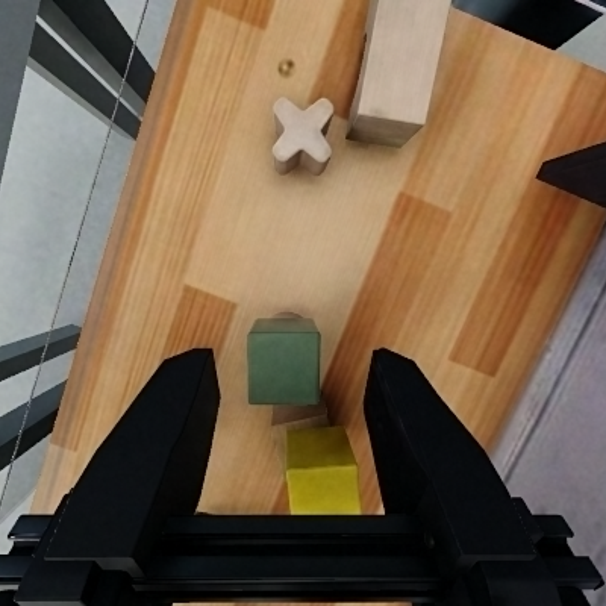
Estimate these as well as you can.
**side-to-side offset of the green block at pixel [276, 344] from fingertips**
left 3 millimetres

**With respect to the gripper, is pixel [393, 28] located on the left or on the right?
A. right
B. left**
A. right

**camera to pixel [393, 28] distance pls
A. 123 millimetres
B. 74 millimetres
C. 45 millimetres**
A. 123 millimetres

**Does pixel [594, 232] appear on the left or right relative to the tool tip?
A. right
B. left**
A. right

